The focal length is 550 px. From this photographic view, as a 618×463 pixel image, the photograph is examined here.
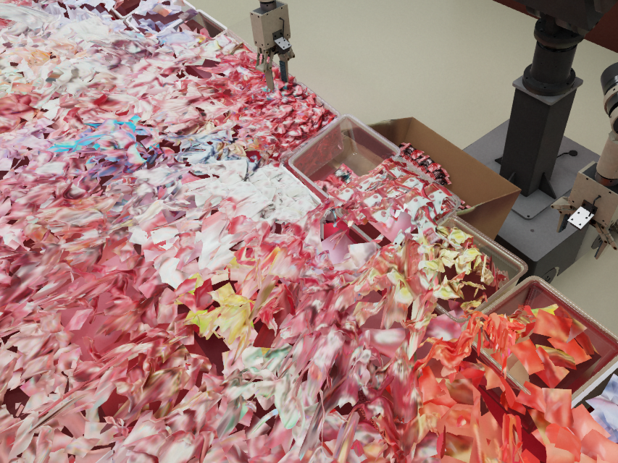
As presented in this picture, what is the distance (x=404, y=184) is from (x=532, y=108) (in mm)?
700

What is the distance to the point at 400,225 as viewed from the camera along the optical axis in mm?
1118

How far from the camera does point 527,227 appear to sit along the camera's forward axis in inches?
69.55

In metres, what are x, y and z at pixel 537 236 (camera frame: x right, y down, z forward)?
(0.713, 0.017, 1.739)

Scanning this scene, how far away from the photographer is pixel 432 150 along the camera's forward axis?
5.392 ft

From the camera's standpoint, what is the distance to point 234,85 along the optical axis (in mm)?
1410

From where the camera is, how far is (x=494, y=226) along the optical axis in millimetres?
1492

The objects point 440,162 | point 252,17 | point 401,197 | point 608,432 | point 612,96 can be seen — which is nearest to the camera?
point 608,432

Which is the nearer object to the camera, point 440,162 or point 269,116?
point 269,116

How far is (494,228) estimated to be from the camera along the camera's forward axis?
1502 mm

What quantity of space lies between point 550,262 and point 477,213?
22.20 inches

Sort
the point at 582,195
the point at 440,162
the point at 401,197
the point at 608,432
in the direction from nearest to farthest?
the point at 608,432 → the point at 582,195 → the point at 401,197 → the point at 440,162

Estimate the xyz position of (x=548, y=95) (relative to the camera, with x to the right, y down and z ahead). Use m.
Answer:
(0.658, -0.376, 1.533)

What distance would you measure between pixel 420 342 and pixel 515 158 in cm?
106.2

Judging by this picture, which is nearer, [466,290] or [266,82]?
[466,290]

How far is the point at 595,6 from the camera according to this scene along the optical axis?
3.783 feet

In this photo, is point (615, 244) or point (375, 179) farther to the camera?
point (375, 179)

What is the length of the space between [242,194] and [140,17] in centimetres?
102.8

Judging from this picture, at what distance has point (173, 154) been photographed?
4.217 ft

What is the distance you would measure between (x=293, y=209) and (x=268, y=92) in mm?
389

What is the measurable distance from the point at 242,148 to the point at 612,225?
787 mm

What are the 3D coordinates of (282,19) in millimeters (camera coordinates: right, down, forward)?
(-60, -483, 1250)

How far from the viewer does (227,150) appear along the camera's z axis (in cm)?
127.6
